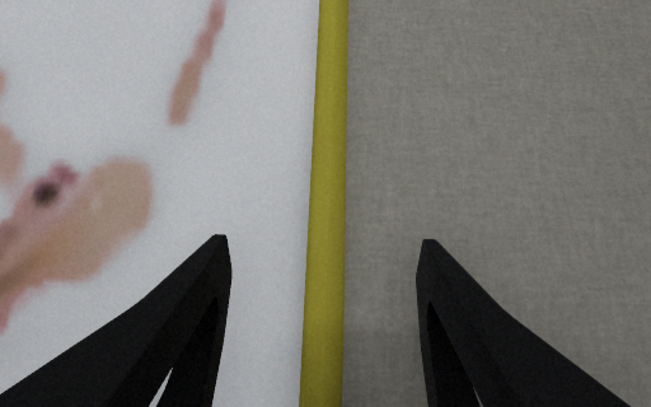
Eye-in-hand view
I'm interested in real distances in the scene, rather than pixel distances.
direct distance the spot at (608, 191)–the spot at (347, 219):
0.08 m
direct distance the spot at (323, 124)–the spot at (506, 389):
0.11 m
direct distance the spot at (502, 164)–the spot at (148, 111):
0.12 m
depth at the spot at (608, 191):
0.15 m
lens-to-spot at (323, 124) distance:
0.16 m
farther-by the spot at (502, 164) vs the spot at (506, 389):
0.09 m
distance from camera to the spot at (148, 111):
0.17 m
